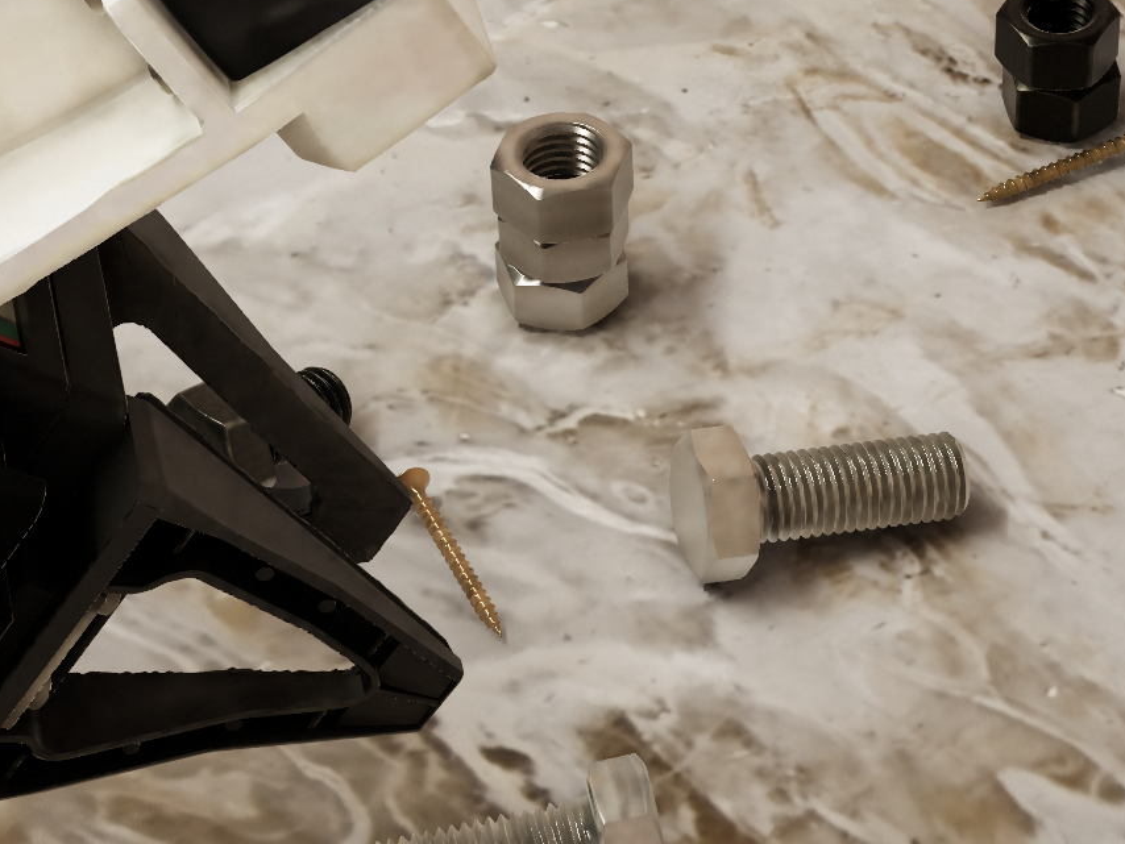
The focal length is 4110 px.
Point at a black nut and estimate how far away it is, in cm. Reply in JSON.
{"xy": [1046, 109], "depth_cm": 78.9}
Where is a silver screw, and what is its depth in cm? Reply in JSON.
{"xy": [903, 483], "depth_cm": 70.6}
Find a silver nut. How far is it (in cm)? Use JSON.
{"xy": [586, 210], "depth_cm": 73.8}
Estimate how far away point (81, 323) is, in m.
0.56
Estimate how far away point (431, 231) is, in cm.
78.3
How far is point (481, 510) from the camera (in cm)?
72.5
